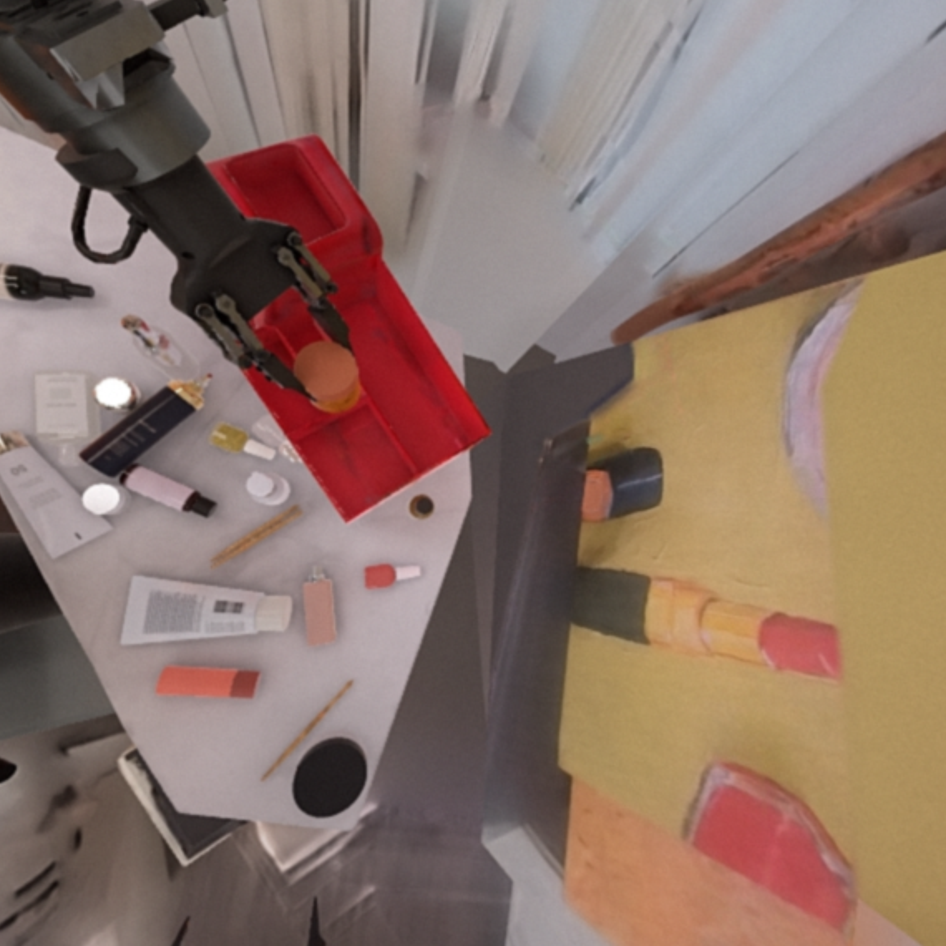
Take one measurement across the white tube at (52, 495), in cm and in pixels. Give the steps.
Real size ≈ 12.3 cm
Edges: (22, 446), (82, 544)
Size in the image = √((82 - 22)² + (544 - 446)²) = 115 px
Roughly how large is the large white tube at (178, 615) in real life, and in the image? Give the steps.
Real size ≈ 14.7 cm
Edges: (126, 608), (255, 626)
Size in the image = √((255 - 126)² + (626 - 608)²) = 130 px
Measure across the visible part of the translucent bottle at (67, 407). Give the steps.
Real size ≈ 8.5 cm
Edges: (67, 370), (67, 442)
Size in the image = 442 - 370 = 72 px
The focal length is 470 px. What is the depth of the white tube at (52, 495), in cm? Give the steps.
Depth = focal length · real size / size in the image = 470 · 12.3 / 115 = 50.3 cm
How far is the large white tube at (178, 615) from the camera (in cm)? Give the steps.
Depth = focal length · real size / size in the image = 470 · 14.7 / 130 = 53.1 cm
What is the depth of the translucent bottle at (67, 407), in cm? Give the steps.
Depth = focal length · real size / size in the image = 470 · 8.5 / 72 = 55.5 cm
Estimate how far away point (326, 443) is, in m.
0.518
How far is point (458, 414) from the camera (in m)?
0.550
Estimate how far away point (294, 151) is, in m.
0.445
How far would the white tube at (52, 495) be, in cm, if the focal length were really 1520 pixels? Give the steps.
Depth = focal length · real size / size in the image = 1520 · 12.3 / 115 = 162.6 cm
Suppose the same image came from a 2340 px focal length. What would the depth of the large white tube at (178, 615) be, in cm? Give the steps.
Depth = focal length · real size / size in the image = 2340 · 14.7 / 130 = 264.6 cm
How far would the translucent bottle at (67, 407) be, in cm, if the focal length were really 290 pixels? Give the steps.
Depth = focal length · real size / size in the image = 290 · 8.5 / 72 = 34.2 cm
